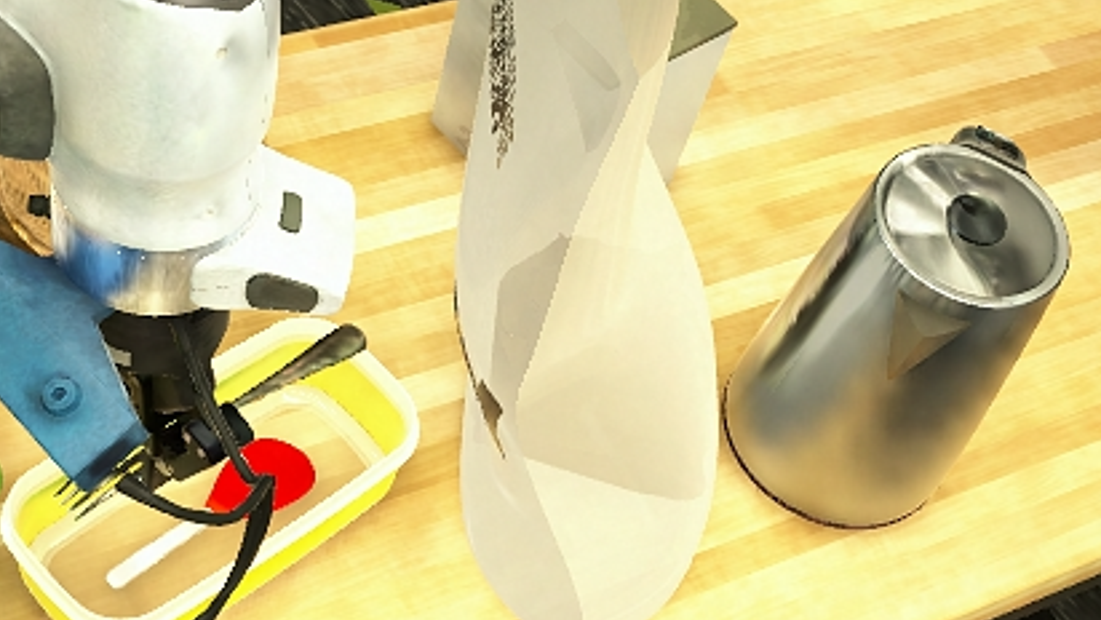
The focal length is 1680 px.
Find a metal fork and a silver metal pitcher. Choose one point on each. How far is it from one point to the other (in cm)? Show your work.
Metal fork: pixel (292, 372), depth ≈ 94.5 cm
Silver metal pitcher: pixel (867, 434), depth ≈ 101.3 cm
Difference in the image plane ≈ 34.1 cm
Depth difference = 101.3 - 94.5 = 6.8 cm
Straight-line distance = sqrt(difference in the image plane^2 + depth difference^2) = sqrt(34.1^2 + 6.8^2) = 34.8 cm
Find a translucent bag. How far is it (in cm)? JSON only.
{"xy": [559, 255], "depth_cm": 75.6}
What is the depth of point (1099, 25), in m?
1.414
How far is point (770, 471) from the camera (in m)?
1.077
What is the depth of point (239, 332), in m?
1.090
